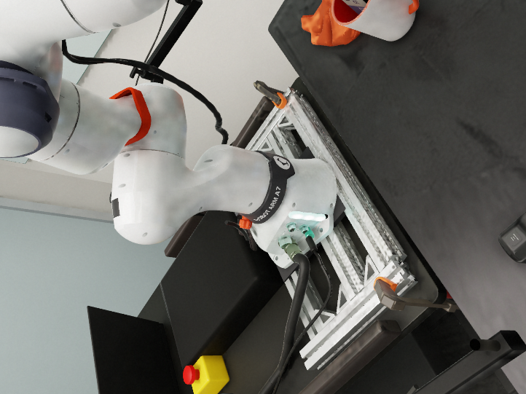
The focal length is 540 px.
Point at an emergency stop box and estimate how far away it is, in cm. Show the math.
Pixel: (213, 370)
Edges: (185, 383), (227, 370)
Span in the image = sqrt((227 - 185)^2 + (383 - 370)^2) = 44 px
True span: about 9.5 cm
Depth = focal length * true span / span in the image = 540 * 9.5 / 44 = 116.6 cm
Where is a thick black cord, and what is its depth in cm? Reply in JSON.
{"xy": [300, 293], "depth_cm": 94.3}
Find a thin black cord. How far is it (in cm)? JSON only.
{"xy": [314, 250], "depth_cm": 93.7}
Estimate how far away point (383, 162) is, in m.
0.911
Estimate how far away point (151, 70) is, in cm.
76.6
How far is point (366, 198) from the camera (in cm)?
93.1
